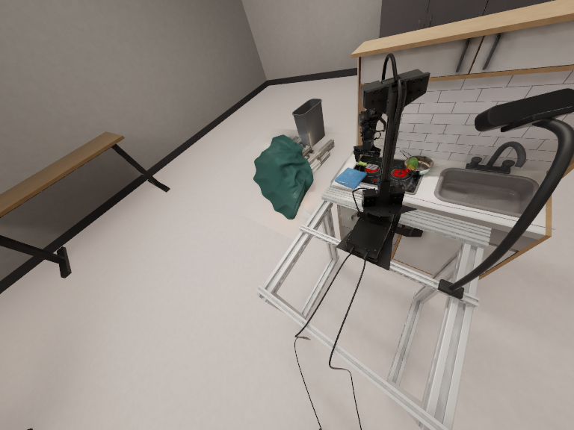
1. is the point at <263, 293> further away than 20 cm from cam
yes
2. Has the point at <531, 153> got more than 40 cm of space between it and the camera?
yes
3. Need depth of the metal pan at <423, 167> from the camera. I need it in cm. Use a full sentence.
Measured from the camera, the metal pan at <423, 167> is 72.8 cm away.
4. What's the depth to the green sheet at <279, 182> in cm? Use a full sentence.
The distance between the camera and the green sheet at <279, 182> comes out to 159.3 cm.
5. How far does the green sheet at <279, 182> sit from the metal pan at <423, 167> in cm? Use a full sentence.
From the metal pan at <423, 167> to the green sheet at <279, 182> it is 107.5 cm.
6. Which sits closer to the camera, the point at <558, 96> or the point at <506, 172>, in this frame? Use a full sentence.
When the point at <558, 96> and the point at <506, 172> are compared by distance to the camera, the closer is the point at <558, 96>.
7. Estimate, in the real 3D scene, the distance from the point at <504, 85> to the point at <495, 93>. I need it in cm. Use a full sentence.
The estimated distance from the point at <495, 93> to the point at <504, 85> is 2.2 cm.
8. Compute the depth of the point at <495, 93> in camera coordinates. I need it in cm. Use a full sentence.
Along the camera's viewing axis, the point at <495, 93> is 52.0 cm out.
